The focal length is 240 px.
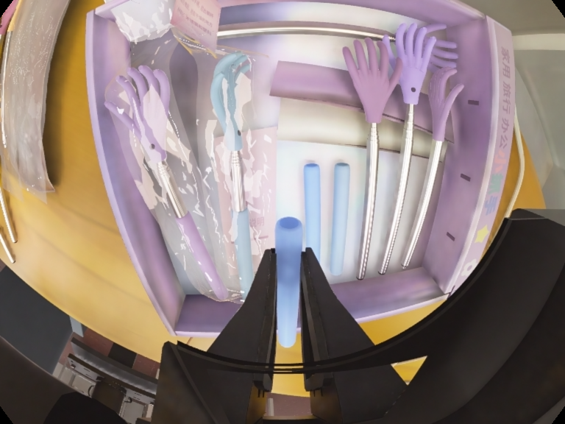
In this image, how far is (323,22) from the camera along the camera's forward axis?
12.4 cm

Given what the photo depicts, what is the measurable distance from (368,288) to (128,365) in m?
0.473

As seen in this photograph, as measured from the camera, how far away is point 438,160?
0.532ft

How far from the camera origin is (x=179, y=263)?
0.214 meters

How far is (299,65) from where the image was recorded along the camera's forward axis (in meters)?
0.145

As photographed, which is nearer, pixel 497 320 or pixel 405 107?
pixel 497 320

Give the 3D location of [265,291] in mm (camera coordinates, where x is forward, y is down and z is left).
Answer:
(81, 29, 6)

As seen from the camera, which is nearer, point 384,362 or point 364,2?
point 384,362

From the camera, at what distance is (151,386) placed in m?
0.330

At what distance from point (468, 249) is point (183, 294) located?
0.289 meters

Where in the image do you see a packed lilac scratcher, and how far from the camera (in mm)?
(158, 161), 129 mm

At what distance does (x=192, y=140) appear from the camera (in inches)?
6.50

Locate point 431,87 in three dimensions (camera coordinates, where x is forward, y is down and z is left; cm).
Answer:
(14.4, -10.0, -11.9)

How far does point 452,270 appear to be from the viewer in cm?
18.3

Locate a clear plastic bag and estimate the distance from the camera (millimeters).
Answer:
(23,178), 139 millimeters

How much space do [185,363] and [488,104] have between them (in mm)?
211

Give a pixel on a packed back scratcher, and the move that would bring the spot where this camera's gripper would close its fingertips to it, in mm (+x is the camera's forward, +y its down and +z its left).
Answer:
(219,121), offset (15, -74, 39)

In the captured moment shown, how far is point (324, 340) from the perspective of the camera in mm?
60

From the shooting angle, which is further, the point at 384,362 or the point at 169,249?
the point at 169,249

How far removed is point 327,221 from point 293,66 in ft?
0.424
